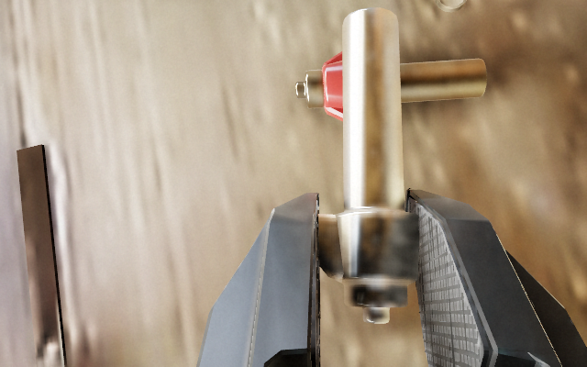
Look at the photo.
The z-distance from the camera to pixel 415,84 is 13.6 centimeters.
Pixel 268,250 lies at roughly 7.2 centimeters from the camera.
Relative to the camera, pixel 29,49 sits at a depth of 17.1 centimeters.
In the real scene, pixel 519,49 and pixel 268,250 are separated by 11.5 centimeters, point to point.
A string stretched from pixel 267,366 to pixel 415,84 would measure 10.1 centimeters.
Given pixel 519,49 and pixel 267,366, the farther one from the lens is pixel 519,49.
